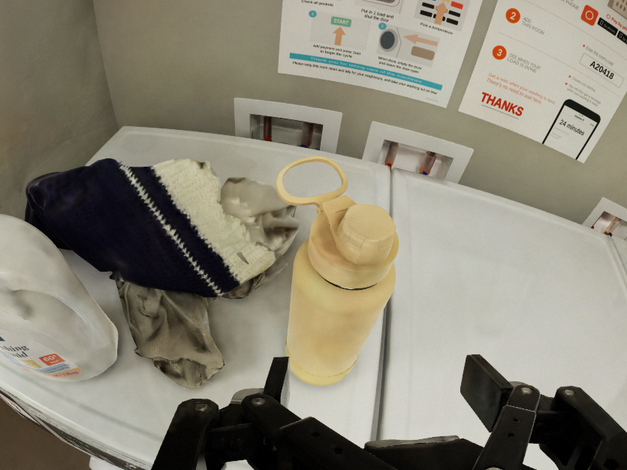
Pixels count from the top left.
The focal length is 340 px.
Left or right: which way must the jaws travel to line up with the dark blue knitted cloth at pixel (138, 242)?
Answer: left
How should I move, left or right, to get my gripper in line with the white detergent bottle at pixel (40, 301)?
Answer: left
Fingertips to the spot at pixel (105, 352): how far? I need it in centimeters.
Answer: 36.4 centimetres
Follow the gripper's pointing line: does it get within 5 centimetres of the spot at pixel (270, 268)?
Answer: nope
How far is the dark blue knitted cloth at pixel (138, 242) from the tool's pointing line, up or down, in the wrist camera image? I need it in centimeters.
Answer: 4.1 centimetres up
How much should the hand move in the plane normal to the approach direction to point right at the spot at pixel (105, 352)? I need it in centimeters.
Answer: 29.7 centimetres left / 9.2 centimetres down
